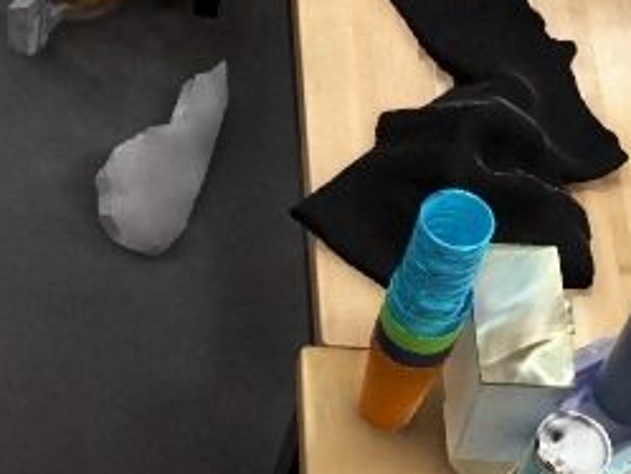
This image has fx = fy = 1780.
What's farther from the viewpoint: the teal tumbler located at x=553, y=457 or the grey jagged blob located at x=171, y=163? grey jagged blob
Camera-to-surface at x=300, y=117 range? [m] 2.31
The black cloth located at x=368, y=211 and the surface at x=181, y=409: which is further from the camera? surface at x=181, y=409
